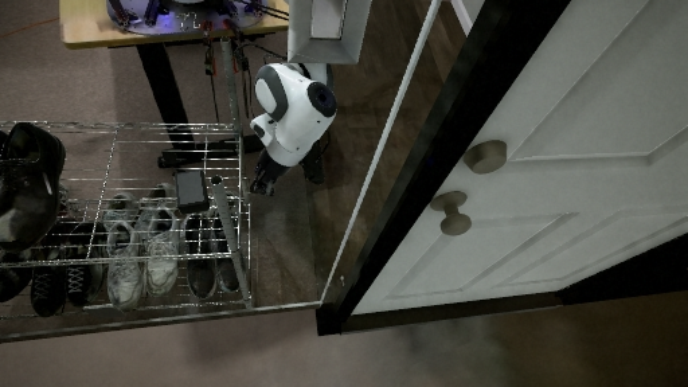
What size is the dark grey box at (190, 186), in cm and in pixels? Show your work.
True size: about 10.7 cm
Edge pixels: (188, 172), (194, 213)
Size in the image = sqrt((194 - 188)^2 + (213 - 172)^2) = 41 px
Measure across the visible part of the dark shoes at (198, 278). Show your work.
True size: about 9.2 cm
Edge pixels: (187, 278), (216, 278)
Size in the image = 216 - 187 = 29 px
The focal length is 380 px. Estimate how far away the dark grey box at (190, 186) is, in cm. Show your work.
Distance = focal length * true size / size in the image = 380 * 10.7 / 41 = 99.2 cm
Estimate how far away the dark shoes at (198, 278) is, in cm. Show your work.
Distance = focal length * true size / size in the image = 380 * 9.2 / 29 = 120.6 cm
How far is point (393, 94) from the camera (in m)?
2.116
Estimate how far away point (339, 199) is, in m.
1.728
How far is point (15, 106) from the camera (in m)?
1.713
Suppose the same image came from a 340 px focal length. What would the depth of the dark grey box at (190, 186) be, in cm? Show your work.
Distance = focal length * true size / size in the image = 340 * 10.7 / 41 = 88.7 cm
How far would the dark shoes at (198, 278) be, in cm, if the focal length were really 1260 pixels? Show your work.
Distance = focal length * true size / size in the image = 1260 * 9.2 / 29 = 399.7 cm
